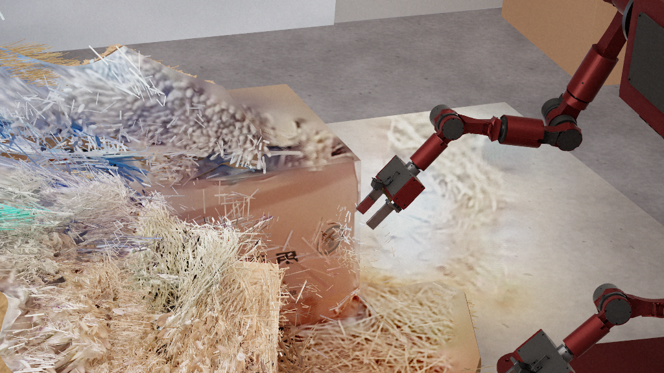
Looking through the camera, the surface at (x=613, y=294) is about 11.2 ft away.
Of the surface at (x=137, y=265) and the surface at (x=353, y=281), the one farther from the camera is the surface at (x=353, y=281).
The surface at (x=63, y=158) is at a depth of 14.7 ft.
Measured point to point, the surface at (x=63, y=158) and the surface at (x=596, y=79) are 4.6 ft apart.
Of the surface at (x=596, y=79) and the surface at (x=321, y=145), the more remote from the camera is the surface at (x=321, y=145).
